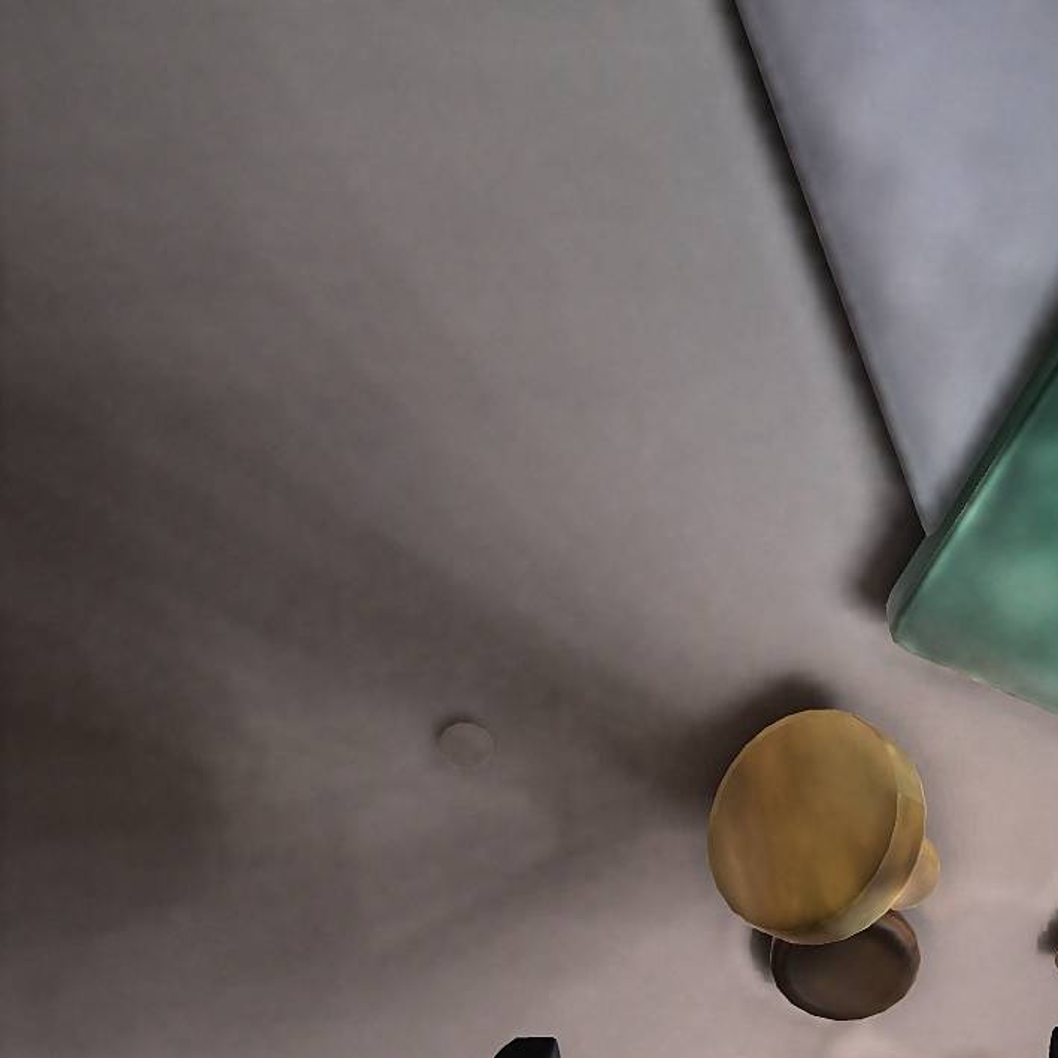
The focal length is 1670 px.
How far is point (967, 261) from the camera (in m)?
0.112
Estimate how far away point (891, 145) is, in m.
0.109
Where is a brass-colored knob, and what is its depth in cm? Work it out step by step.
Position in the image: (830, 864)
Edges: (791, 714), (841, 939)
Size in the image = sqrt((841 - 791)^2 + (939 - 714)^2) = 230 px
Physical size ≈ 1.8 cm
Distance from the camera = focal length * physical size / size in the image = 1670 * 1.8 / 230 = 13.1 cm
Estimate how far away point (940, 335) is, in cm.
11.5
